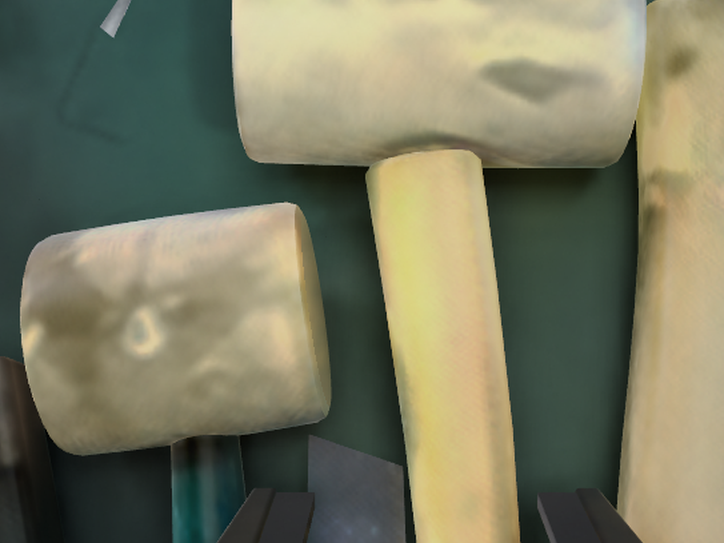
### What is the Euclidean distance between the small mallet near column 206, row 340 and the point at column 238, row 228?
2.4 cm

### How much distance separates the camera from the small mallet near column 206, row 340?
20.0 cm

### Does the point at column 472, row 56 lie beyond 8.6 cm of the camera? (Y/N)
Y

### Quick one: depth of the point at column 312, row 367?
20.3 cm

